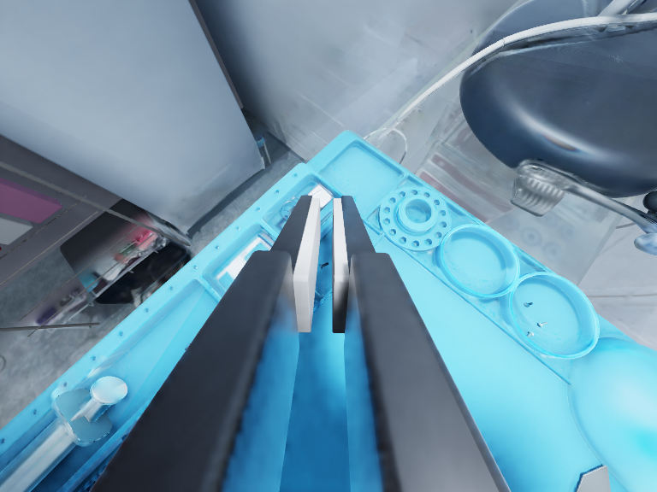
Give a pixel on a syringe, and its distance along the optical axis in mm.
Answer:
[56,442], 88 mm

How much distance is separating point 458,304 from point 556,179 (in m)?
0.091

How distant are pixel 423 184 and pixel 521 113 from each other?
0.210 feet

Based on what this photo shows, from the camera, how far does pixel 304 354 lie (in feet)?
0.349

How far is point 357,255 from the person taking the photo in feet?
0.123

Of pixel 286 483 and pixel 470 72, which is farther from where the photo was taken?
pixel 470 72

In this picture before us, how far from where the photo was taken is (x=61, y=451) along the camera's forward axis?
8.9 centimetres

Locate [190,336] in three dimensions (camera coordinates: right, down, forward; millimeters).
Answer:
(-72, 47, 111)

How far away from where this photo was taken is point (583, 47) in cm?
12.7

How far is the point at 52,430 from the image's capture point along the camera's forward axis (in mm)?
88

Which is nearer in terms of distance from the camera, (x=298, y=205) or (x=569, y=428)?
(x=298, y=205)

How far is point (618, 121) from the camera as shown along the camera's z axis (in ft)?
0.369

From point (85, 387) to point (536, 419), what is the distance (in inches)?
8.37

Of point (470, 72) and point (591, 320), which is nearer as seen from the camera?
point (591, 320)

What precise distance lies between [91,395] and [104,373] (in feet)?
0.060

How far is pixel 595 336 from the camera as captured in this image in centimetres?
9.9

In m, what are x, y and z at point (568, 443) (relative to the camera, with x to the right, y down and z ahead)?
(0.104, 0.086, 0.093)

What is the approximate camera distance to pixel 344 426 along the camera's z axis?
0.097 meters
